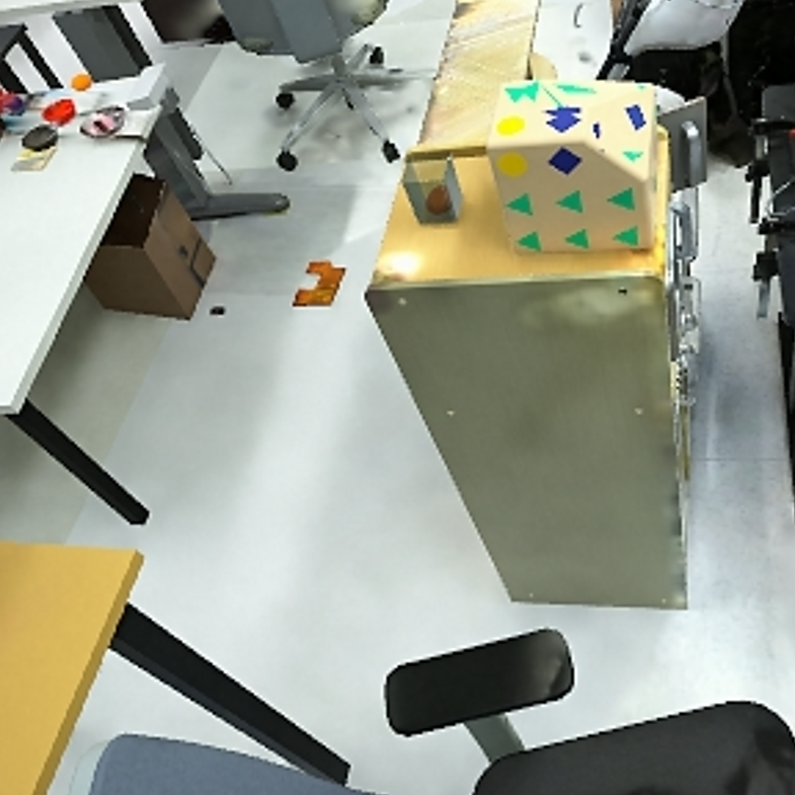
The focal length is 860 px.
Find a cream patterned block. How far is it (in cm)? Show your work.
Pixel: (542, 169)
Endpoints: (572, 80), (572, 253)
Apparent size = 253 − 80 = 173 px
True size ≈ 20.5 cm
Distance from the camera = focal length × true size ÷ apparent size = 860 × 20.5 ÷ 173 = 101.9 cm
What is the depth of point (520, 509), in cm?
154.7
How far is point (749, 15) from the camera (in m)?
2.413
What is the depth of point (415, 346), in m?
1.191
